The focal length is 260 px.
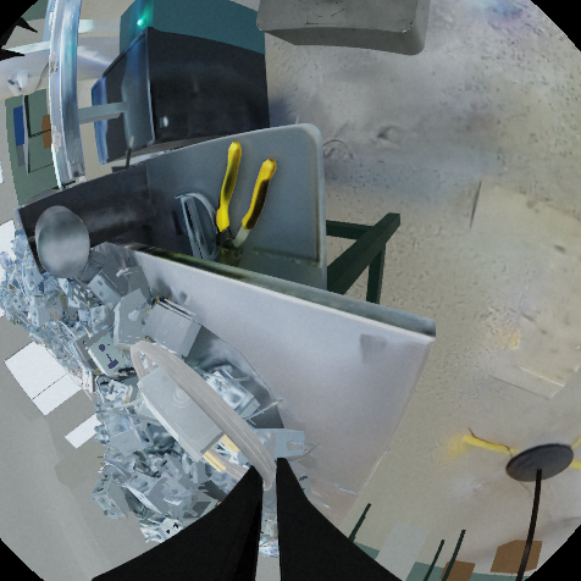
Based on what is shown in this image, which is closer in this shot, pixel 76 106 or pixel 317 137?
pixel 317 137

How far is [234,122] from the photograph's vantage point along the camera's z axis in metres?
0.801

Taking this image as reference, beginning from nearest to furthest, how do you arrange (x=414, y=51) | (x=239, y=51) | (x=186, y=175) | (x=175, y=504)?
(x=175, y=504) → (x=186, y=175) → (x=414, y=51) → (x=239, y=51)

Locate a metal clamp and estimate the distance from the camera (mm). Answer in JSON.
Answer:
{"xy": [189, 219], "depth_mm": 290}

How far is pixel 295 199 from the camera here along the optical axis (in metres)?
0.207

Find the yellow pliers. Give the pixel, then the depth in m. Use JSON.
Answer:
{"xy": [233, 253], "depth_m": 0.264}

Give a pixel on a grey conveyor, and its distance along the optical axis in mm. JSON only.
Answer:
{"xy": [65, 111], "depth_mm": 365}

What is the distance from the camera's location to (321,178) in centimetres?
18.9

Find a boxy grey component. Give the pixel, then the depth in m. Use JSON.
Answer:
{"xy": [109, 352], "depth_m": 0.189}

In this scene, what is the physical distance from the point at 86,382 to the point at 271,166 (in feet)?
1.094

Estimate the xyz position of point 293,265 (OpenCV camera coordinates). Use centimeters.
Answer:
(0.3, -2.3, 24.2)

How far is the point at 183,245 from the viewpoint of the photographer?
13.20 inches

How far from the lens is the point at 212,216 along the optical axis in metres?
0.263

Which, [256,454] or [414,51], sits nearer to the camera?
[256,454]

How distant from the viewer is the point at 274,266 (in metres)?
0.257

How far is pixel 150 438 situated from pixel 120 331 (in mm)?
133

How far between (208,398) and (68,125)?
0.767 metres

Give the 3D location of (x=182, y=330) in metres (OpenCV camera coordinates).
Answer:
(-0.089, 0.033, 0.200)

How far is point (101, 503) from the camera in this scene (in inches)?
6.10

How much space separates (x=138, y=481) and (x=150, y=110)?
821mm

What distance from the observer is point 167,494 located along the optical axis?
174mm

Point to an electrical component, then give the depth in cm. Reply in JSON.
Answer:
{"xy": [199, 419], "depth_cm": 9.9}
